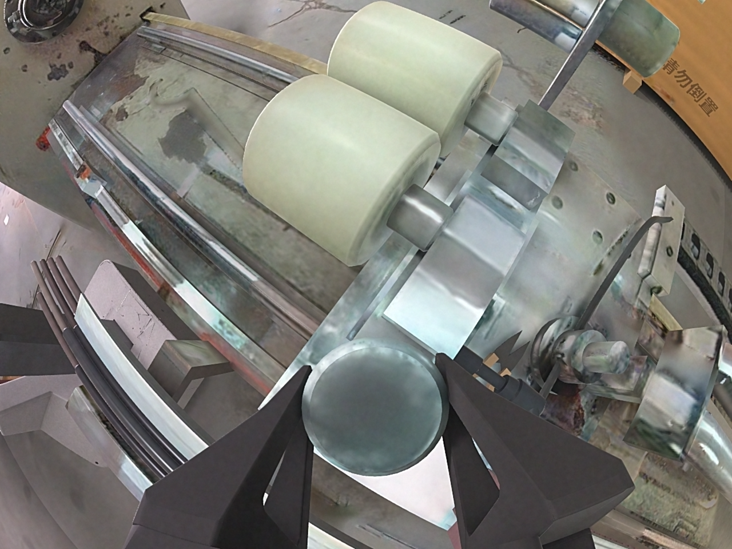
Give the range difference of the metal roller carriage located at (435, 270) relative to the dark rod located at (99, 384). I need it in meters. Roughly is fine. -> -0.10 m
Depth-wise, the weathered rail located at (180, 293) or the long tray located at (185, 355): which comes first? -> the long tray
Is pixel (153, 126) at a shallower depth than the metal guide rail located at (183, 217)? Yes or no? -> no
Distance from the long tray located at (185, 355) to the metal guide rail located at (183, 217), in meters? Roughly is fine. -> 0.16 m
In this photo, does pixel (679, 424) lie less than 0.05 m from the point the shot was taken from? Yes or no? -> no
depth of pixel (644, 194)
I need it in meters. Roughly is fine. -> 1.12 m
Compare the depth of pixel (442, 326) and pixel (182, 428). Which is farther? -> pixel (182, 428)
